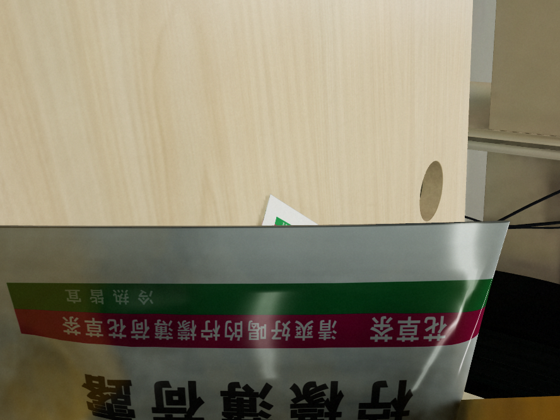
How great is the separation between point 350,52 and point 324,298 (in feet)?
0.957

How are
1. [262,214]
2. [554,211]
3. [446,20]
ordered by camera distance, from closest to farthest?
[262,214] → [446,20] → [554,211]

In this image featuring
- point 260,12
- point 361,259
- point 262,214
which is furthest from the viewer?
point 262,214

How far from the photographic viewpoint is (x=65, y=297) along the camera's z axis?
75 mm

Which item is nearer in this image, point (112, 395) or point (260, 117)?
point (112, 395)

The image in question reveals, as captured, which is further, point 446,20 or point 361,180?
point 446,20

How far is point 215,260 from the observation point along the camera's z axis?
72mm

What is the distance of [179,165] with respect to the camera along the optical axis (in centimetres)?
24.7

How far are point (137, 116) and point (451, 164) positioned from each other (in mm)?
358

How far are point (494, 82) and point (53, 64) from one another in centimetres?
165.9

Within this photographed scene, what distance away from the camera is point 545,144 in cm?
165.9

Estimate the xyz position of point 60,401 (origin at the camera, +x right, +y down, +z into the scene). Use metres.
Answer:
(-0.030, 0.026, 0.083)

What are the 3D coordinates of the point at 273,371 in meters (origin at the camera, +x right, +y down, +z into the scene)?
(-0.001, 0.020, 0.076)

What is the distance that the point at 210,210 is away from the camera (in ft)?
0.878

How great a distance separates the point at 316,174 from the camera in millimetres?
337

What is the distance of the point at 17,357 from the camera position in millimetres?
81

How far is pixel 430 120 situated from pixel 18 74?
0.341 m

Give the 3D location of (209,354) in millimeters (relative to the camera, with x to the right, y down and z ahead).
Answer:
(-9, 18, 76)

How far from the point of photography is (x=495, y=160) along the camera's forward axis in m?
1.763

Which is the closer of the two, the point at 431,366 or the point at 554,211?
the point at 431,366

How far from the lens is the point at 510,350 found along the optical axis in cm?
151.4

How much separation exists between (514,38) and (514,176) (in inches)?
15.34
